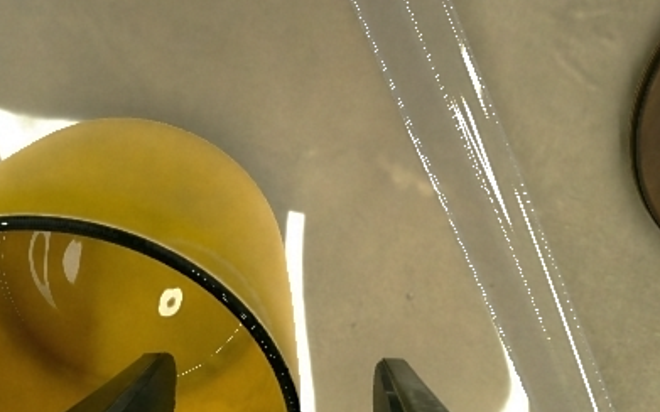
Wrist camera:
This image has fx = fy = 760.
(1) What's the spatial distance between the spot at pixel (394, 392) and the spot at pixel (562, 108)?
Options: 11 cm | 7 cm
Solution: 11 cm
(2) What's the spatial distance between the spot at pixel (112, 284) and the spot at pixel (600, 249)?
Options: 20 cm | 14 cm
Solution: 14 cm
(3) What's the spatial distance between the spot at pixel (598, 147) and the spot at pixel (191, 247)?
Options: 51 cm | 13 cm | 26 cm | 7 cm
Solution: 13 cm
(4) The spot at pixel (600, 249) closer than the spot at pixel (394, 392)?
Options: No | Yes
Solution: No
